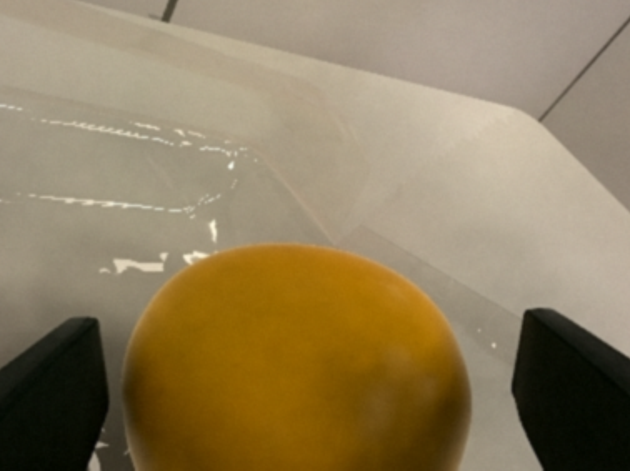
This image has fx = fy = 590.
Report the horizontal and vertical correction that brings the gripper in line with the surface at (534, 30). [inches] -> Right 7.5 in, then up 1.1 in
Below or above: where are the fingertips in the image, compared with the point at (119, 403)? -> Above
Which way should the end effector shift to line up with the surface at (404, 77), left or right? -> Right
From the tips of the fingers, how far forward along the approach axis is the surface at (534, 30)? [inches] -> 15.3 in
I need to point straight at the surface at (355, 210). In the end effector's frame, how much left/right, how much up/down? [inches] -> Right 1.0 in, then down 1.3 in
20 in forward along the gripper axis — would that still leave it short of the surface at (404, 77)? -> Nope
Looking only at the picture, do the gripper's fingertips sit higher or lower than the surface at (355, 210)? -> Lower
